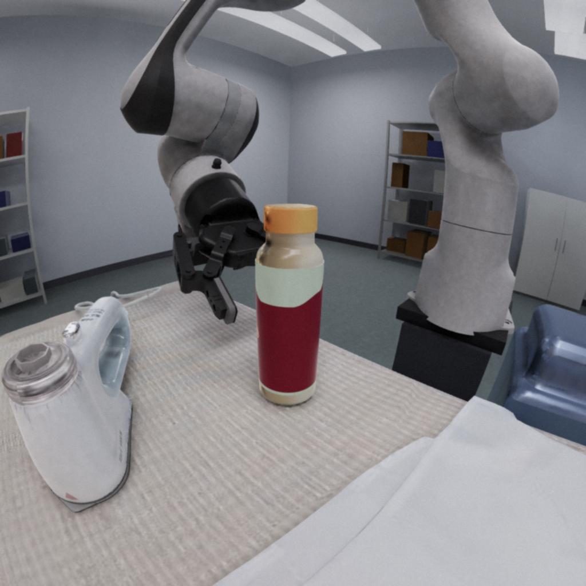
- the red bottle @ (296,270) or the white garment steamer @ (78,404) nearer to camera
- The white garment steamer.
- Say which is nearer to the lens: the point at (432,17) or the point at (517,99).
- The point at (517,99).
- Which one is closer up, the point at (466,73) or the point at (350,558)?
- The point at (350,558).
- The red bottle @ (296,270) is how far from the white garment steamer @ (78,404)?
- 169 mm.
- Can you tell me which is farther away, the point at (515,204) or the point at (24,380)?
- The point at (515,204).
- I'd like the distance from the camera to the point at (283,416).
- 244 mm.
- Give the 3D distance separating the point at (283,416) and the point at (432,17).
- 514 mm.
